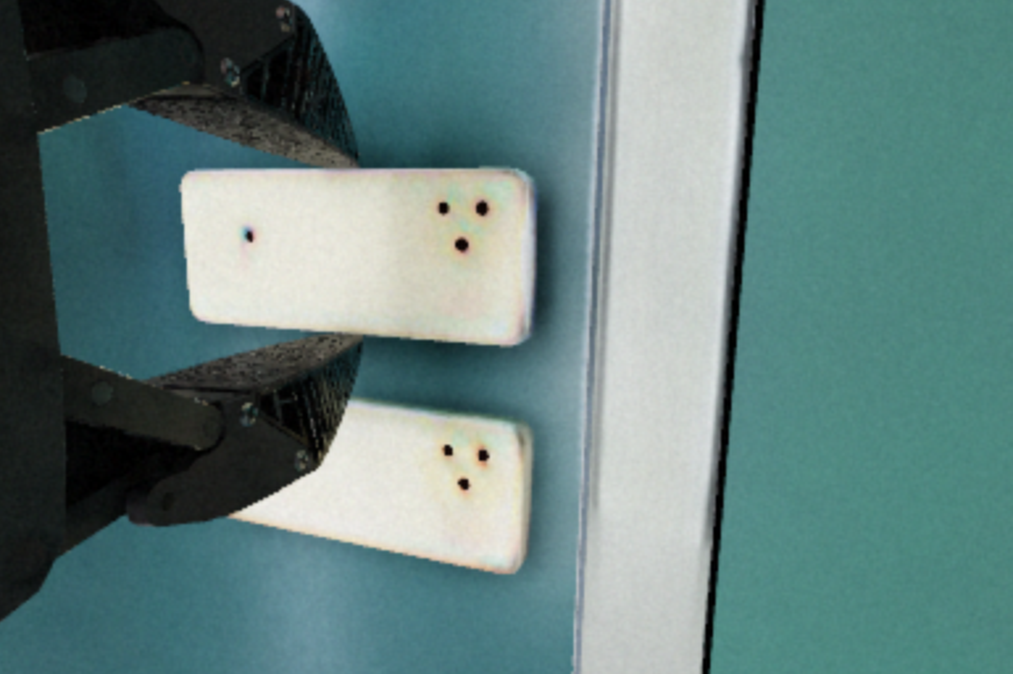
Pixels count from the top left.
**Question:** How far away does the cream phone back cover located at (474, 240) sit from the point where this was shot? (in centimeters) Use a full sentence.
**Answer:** The distance from the camera to the cream phone back cover located at (474, 240) is 17 centimeters.

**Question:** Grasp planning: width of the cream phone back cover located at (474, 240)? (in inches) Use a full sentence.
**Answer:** The cream phone back cover located at (474, 240) has a width of 2 inches.

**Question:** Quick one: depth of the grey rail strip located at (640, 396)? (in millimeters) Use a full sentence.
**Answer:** Looking through the camera, the grey rail strip located at (640, 396) is about 179 millimeters away.

